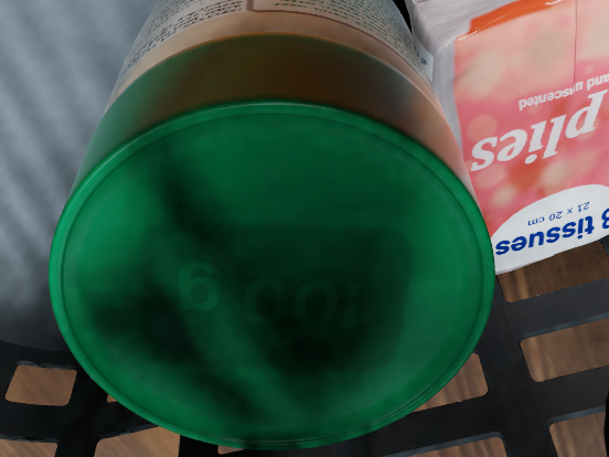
point 320,206 z-depth (inches):
4.4
point 92,321 z-depth (inches):
4.8
point 537,264 z-depth (inches):
10.1
point 254,123 z-depth (inches):
4.1
point 70,266 z-depth (inches):
4.5
point 332,442 z-depth (inches):
5.4
distance from camera to point 50,339 (inches):
8.6
line length point 537,264 to point 254,123 (inches):
6.9
